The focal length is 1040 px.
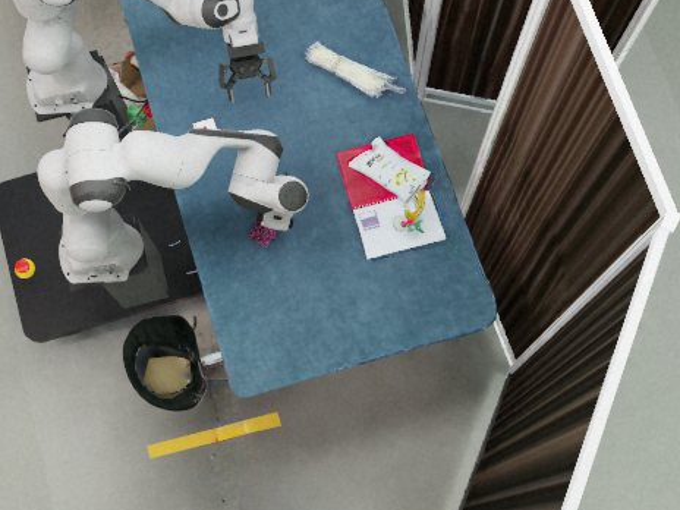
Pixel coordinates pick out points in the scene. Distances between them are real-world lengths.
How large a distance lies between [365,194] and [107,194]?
89.9 centimetres

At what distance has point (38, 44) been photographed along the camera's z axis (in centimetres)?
251.8

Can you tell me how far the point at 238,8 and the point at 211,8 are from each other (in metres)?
0.077

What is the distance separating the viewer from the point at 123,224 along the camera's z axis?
2.616 m

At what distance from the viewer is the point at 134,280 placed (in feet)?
9.398

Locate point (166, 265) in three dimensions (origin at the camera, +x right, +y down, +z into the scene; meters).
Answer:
(-0.561, 0.036, 3.352)

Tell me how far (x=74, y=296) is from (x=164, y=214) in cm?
39.3

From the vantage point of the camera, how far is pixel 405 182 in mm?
2807

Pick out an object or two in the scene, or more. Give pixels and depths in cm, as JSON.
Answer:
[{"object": "waste bin", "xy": [150, 350], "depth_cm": 324.6}, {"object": "colorful ornament", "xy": [402, 222], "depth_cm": 277.9}, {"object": "white snack bag", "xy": [386, 169], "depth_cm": 280.9}]

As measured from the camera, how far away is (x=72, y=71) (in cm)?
272.4

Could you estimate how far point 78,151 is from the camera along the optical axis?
211.1 centimetres

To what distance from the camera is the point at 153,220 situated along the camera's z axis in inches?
133.57

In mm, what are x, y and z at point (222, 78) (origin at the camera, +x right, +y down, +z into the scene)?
(-301, -451, 2648)

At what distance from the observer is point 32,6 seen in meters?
2.389

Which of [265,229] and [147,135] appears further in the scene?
[265,229]

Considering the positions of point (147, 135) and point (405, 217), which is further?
point (405, 217)

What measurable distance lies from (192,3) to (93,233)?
606 mm

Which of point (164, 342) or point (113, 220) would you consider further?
point (164, 342)
